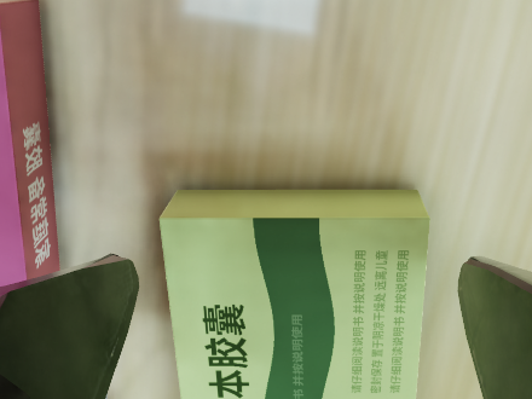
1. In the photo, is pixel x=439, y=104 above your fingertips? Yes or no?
Yes
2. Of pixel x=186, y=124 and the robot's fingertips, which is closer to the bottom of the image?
The robot's fingertips
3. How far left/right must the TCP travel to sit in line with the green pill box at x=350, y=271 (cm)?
1.5 cm to the right
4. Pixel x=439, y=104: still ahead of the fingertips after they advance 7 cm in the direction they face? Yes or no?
No
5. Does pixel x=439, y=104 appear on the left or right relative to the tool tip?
Right
